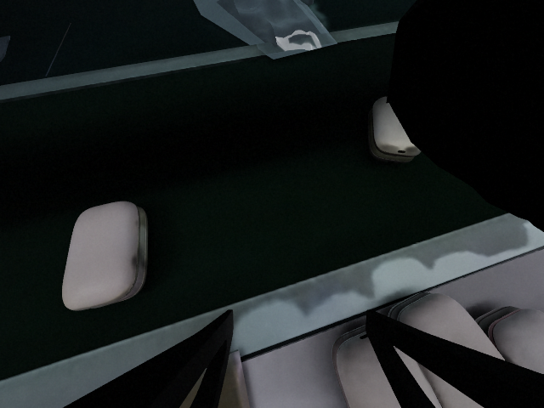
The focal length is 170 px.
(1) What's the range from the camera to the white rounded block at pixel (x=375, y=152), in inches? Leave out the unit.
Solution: 8.6
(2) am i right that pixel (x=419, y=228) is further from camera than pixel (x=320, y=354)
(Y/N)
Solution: Y.
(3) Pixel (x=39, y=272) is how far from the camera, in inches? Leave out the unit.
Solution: 7.1
